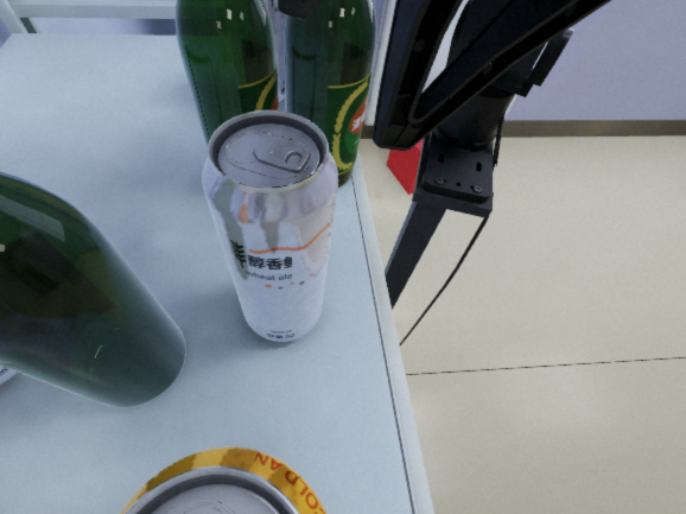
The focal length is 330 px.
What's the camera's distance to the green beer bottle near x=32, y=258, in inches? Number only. 5
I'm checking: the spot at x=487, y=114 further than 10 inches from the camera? Yes
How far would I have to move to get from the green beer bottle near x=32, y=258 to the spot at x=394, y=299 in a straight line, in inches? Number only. 25
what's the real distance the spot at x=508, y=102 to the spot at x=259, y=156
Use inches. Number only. 12
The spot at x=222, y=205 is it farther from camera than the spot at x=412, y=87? Yes
